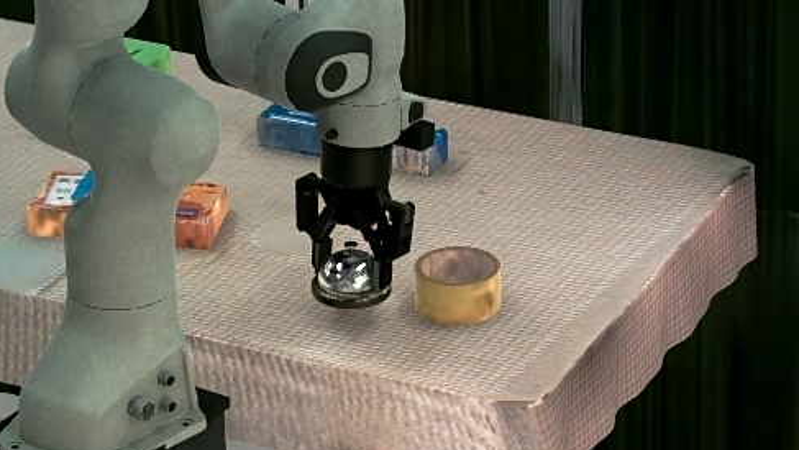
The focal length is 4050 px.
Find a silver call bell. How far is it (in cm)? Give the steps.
Position in the image: (337, 275)
Edge pixels: (326, 259), (372, 305)
Apparent size = √((372 - 326)² + (305 - 259)²) = 65 px
Actual size ≈ 7.0 cm
Distance from the camera = focal length · actual size / apparent size = 4050 · 7.0 / 65 = 436.2 cm
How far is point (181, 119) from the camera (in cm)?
388.4
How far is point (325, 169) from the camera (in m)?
4.207
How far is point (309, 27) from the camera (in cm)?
407.4
